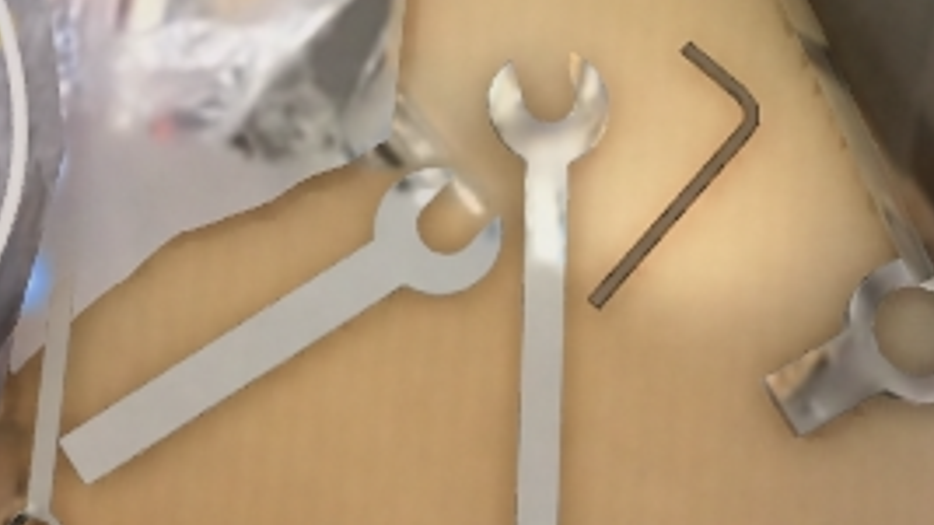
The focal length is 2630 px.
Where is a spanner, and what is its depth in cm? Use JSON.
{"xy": [85, 446], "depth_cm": 76.6}
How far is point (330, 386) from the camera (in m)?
0.772
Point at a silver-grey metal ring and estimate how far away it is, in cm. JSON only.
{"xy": [869, 372], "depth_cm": 75.9}
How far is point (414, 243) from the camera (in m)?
0.777
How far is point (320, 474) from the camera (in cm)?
76.6
